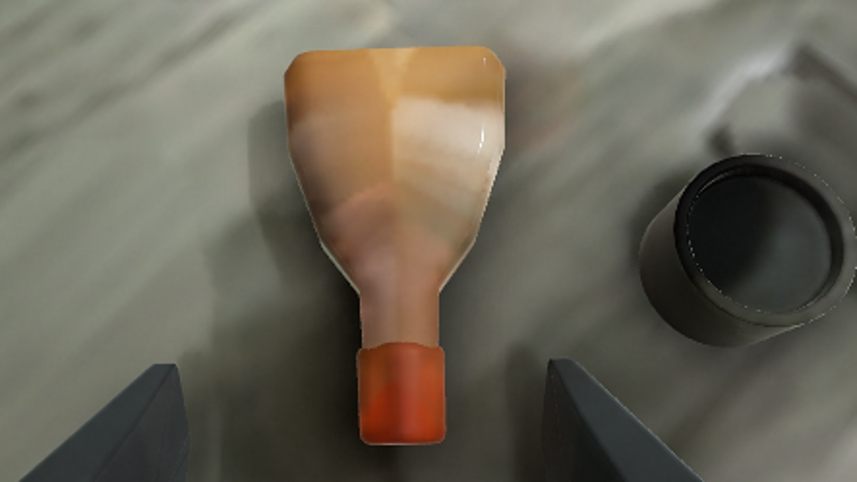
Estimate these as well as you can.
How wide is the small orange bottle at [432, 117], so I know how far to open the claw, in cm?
I'd estimate 2.7 centimetres.

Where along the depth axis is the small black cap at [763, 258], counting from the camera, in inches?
About 4.7 inches from the camera.

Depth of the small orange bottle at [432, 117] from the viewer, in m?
Maybe 0.128 metres.

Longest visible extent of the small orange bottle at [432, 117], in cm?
4.4 centimetres, roughly.

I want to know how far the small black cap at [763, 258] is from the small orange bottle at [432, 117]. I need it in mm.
It comes to 50 millimetres.

